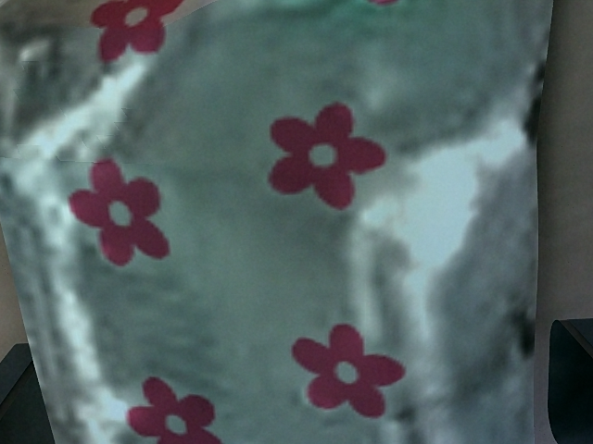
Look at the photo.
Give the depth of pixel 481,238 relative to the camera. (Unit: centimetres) 12.8 centimeters
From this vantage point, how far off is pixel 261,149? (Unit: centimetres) 11.0 centimeters
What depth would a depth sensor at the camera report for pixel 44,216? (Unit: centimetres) 11.1 centimeters
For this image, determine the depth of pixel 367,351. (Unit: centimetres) 12.2 centimeters
